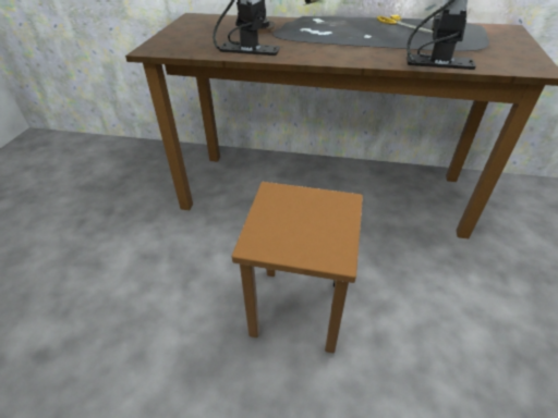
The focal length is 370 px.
I'd like to know the distance between the wooden stool at (310, 222) and the black work mat at (374, 28). Use metres. Answer in JSON.
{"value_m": 0.86}
I'd like to know the distance between the point at (347, 230) and the point at (397, 221). Use metres. Answer in JSON.
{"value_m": 0.73}
I'd like to know the distance between the point at (49, 84) and the point at (105, 223). Use metres. Answer in JSON.
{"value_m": 0.99}
I'd like to know the distance between the point at (542, 145) and the point at (376, 62). Use metres. Answer in JSON.
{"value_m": 1.16}
the camera and the wooden stool at (310, 222) more than 0.64 m apart? Answer in JSON.
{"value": true}
Need depth of the point at (220, 385) from the camera. Use metres. Answer in JSON.
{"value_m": 1.14}
